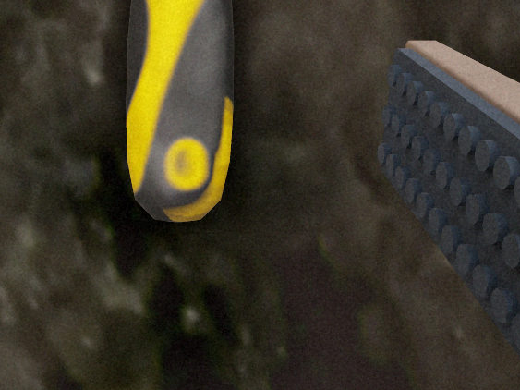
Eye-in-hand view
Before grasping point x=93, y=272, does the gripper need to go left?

yes

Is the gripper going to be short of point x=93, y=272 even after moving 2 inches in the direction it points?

no

